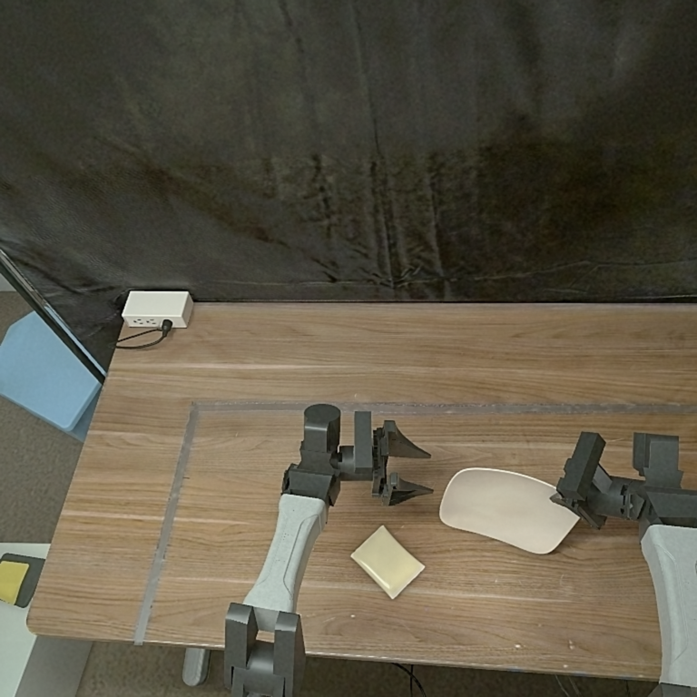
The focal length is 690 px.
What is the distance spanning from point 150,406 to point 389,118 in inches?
30.14

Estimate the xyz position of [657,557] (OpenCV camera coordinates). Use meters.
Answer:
(0.360, 0.243, 0.801)

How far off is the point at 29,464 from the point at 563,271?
75.48 inches

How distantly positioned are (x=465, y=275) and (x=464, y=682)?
3.787ft

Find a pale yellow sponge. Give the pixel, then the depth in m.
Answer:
(393,568), 1.196 m

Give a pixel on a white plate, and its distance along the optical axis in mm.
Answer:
(469, 501), 1169 mm

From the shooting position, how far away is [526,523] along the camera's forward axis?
1170 mm

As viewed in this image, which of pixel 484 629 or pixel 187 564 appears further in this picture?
pixel 187 564

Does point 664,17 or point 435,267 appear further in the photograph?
point 435,267

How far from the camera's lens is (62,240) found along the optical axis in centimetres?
140.5

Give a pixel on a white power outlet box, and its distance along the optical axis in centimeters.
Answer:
(166, 305), 153.7 centimeters

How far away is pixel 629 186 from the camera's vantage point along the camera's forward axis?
1248mm

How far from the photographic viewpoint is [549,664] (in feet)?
3.61

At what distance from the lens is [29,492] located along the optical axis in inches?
92.09

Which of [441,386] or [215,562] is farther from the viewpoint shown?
[441,386]

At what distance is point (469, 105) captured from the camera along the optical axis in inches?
43.91

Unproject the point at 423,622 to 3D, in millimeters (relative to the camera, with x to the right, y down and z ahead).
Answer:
(126, 459, 1156)

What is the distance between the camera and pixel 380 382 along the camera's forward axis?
1.43m

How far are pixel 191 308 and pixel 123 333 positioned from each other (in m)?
0.16

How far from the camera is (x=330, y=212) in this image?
1.32 metres
